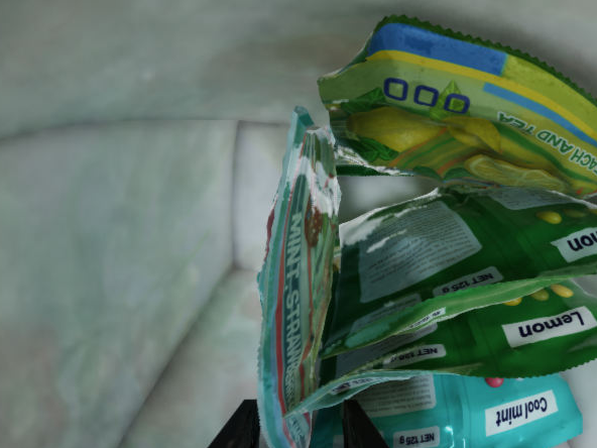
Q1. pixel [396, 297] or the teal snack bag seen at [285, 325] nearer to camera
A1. The teal snack bag seen at [285, 325]

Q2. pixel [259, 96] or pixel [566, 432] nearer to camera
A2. Pixel [566, 432]

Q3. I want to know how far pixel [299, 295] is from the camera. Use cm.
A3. 6.5 cm

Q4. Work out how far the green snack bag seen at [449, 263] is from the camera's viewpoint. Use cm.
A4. 8.2 cm

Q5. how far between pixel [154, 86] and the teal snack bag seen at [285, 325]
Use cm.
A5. 7.5 cm

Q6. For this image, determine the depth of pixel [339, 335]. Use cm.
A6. 8.0 cm

